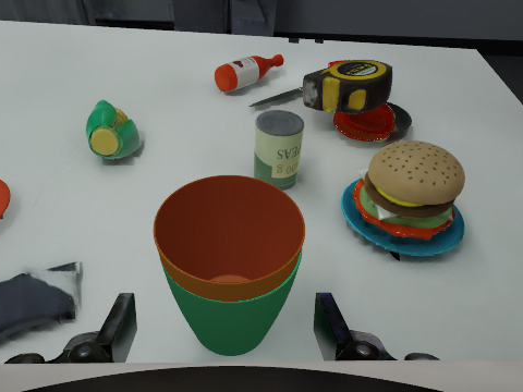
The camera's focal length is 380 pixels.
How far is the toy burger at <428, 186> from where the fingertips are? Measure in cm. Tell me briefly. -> 17.4 centimeters from the fingertips.
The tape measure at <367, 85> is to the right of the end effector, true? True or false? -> True.
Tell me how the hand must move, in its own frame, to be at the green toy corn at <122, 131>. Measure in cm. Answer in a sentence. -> You'd move 10.4 centimeters to the left, 5.3 centimeters up and 21.4 centimeters forward.
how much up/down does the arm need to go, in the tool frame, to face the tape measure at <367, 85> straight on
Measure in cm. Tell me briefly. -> Looks like 9.7 centimeters up.
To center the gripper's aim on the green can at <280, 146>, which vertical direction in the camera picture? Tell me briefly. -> Needs to go up.
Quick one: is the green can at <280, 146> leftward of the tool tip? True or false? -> False.
